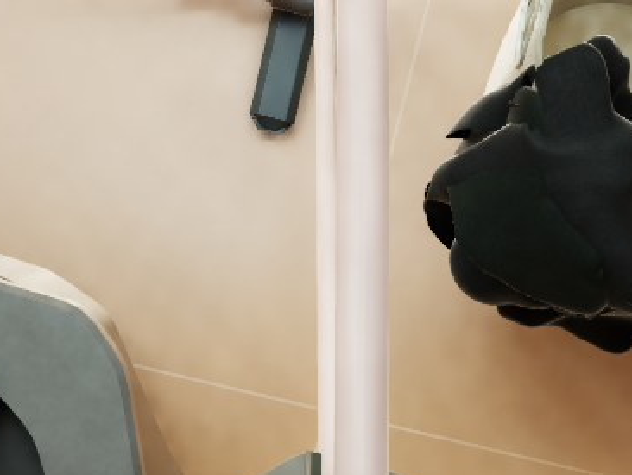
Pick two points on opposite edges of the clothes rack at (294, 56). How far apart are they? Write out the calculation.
Physical span ≈ 4.2 cm
Edge pixels: (260, 62), (307, 69)
Span in pixels = √((307 − 260)² + (69 − 62)²) = 48 px
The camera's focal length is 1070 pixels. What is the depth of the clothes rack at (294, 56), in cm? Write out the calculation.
Distance = focal length × physical span / span in pixels = 1070 × 4.2 / 48 = 93.6 cm
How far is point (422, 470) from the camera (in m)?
1.021
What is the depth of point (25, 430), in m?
0.746
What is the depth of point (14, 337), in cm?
71.5
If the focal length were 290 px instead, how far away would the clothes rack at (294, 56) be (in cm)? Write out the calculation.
Distance = focal length × physical span / span in pixels = 290 × 4.2 / 48 = 25.4 cm
